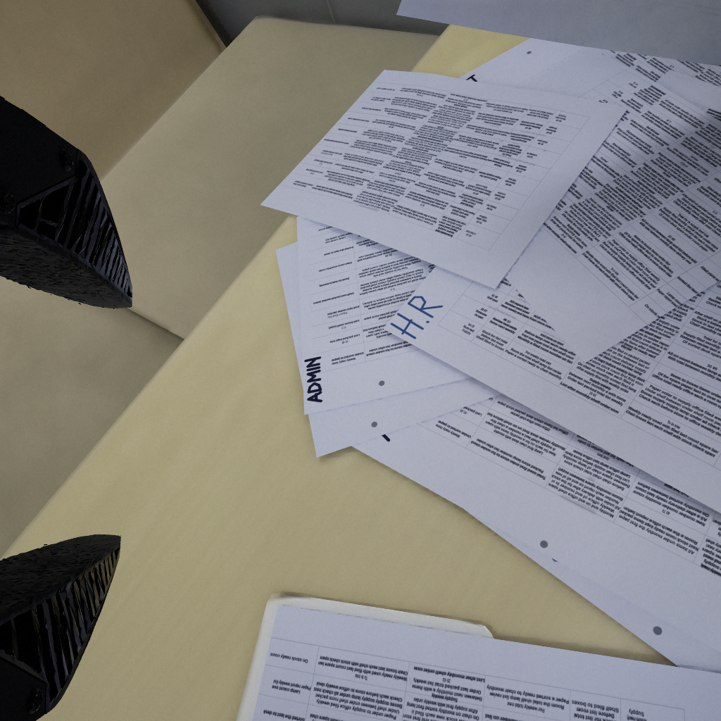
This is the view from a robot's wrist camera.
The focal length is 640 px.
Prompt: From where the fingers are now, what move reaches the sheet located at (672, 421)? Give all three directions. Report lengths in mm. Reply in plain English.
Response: The move is 241 mm right, 1 mm down and 223 mm forward.

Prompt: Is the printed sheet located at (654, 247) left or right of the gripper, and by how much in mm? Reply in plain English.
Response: 254 mm right, more or less.

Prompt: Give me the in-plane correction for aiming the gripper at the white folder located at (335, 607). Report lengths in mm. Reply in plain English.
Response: 34 mm right and 117 mm down should do it.

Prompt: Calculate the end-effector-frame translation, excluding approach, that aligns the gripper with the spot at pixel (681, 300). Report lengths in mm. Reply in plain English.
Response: 262 mm right and 80 mm up in the gripper's own frame.

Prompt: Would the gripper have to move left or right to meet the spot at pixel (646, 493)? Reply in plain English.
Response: I'm going with right.

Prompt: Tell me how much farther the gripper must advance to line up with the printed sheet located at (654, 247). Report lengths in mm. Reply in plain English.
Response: 279 mm forward.

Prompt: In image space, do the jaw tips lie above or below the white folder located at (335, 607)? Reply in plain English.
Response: In the image, the jaw tips are above the white folder located at (335, 607).

